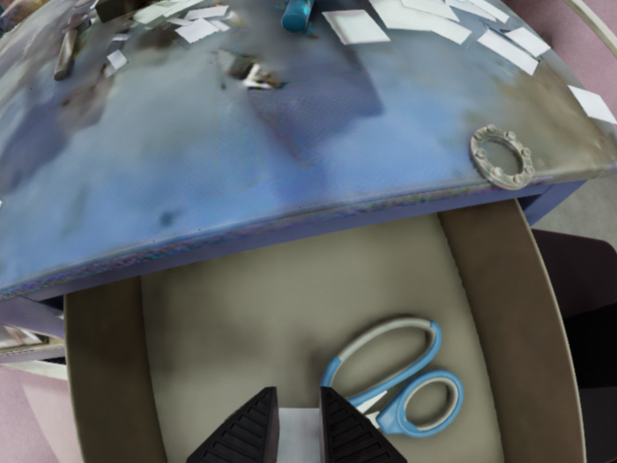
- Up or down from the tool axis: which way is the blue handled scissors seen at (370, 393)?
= down
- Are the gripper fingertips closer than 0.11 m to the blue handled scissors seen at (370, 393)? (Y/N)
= Y
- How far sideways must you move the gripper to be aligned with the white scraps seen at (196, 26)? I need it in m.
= left: 0.041
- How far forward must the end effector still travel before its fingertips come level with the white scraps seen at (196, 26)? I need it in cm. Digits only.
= 3.9
